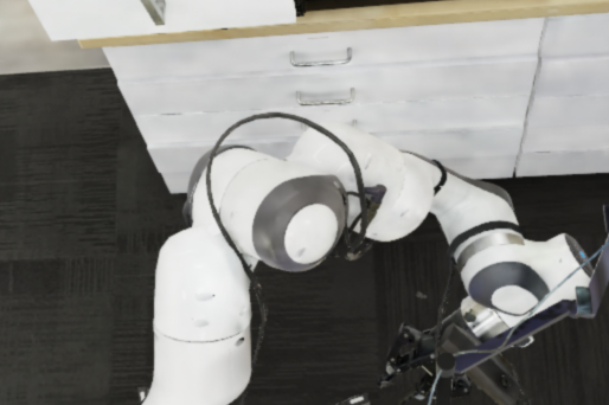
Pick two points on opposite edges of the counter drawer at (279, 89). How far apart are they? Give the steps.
True size: about 76.0 cm
Opposite edges: (124, 99), (535, 73)
Apparent size = sqrt((535 - 124)^2 + (99 - 73)^2) = 412 px
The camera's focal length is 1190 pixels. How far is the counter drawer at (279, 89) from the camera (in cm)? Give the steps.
Distance = focal length * true size / apparent size = 1190 * 76.0 / 412 = 219.5 cm
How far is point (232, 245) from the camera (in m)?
1.31
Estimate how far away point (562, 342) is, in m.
2.58
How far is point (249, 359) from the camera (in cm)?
135.8
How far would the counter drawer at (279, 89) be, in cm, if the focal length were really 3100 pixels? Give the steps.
Distance = focal length * true size / apparent size = 3100 * 76.0 / 412 = 571.8 cm
